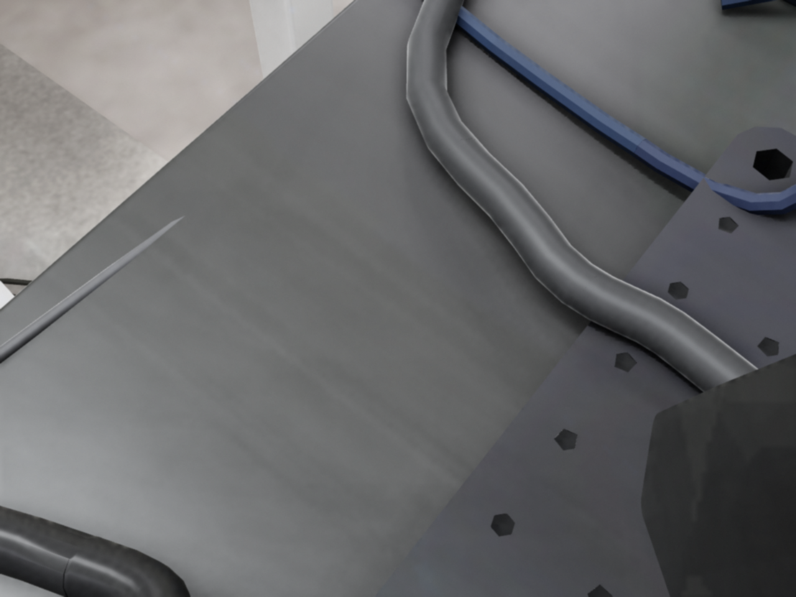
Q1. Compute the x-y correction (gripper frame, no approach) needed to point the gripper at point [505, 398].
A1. The gripper should go 3.5 cm right and 7.7 cm down.

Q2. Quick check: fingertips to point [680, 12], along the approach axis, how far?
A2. It's 23.6 cm.

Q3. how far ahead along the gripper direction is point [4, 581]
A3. 8.5 cm more.

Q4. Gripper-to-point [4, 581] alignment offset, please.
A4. Slide 8.2 cm left and 10.1 cm down.

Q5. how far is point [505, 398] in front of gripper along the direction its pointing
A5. Approximately 12.3 cm.

